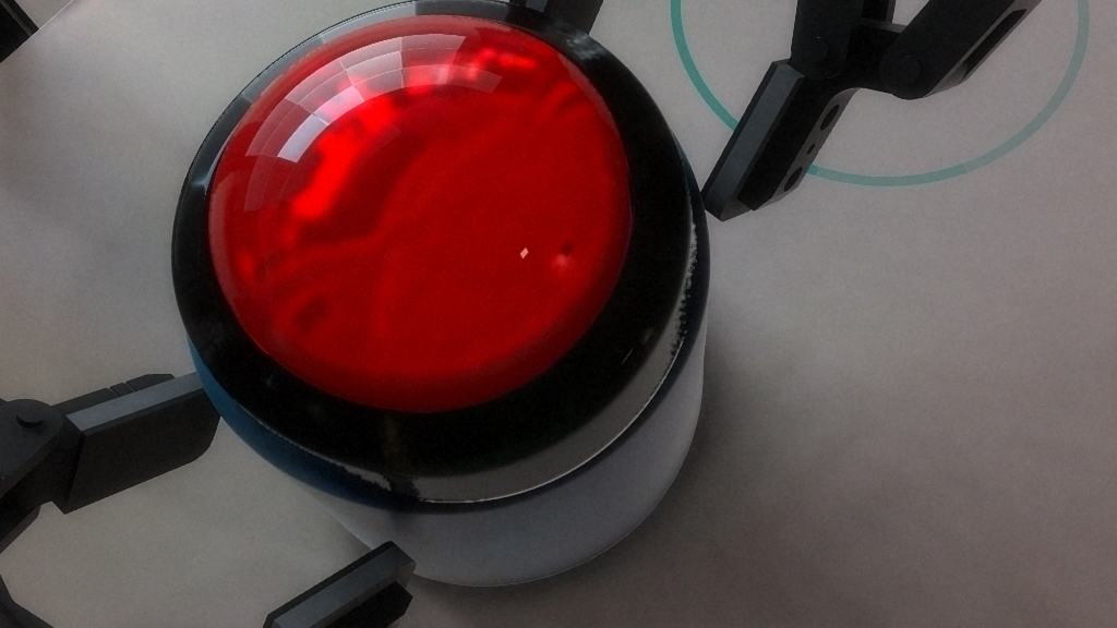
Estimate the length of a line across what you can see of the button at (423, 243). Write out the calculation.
Physical size ~ 12.4 cm
Edges: (241, 90), (683, 462)
Size in the image = sqrt((683 - 241)**2 + (462 - 90)**2) = 578 px
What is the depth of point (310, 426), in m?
0.216
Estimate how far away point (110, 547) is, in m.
0.321
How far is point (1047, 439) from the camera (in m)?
0.304
